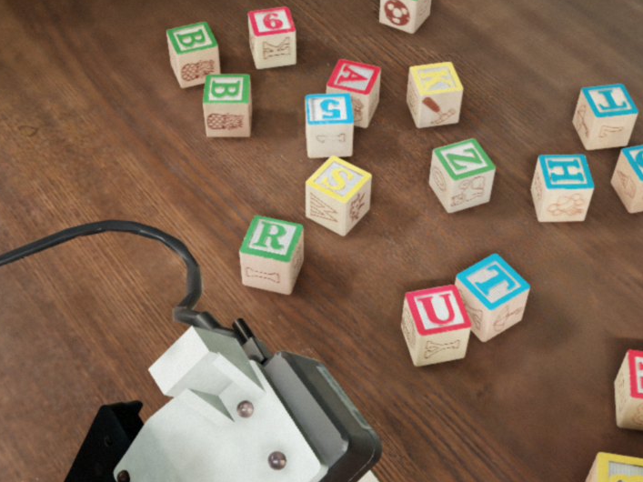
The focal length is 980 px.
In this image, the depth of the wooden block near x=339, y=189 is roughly 59 cm.
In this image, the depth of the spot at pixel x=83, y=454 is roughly 36 cm.
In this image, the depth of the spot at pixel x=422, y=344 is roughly 53 cm.
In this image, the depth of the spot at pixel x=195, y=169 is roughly 64 cm.
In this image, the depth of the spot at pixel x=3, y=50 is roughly 72 cm.
